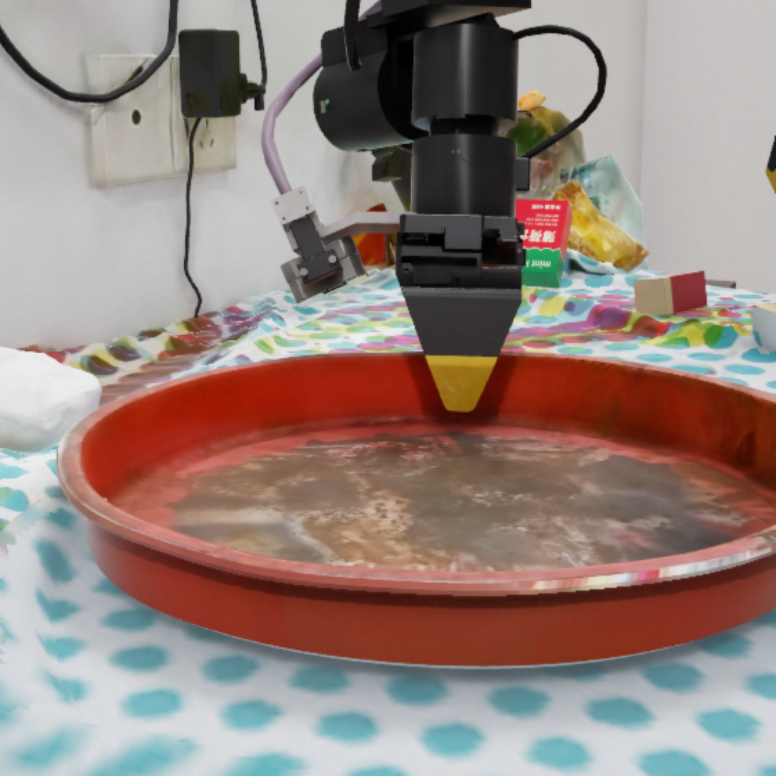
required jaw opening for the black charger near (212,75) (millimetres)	44
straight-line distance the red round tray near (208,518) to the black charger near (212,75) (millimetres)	434
